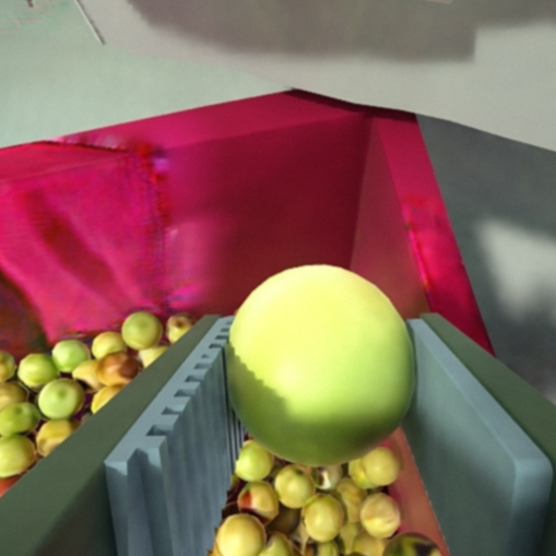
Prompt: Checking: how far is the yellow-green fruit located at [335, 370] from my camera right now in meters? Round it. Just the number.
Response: 0.06

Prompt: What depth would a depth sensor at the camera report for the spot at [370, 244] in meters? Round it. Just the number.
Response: 0.25

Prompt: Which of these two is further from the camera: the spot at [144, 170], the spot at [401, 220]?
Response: spot at [144, 170]

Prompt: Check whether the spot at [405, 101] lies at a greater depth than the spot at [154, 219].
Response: no

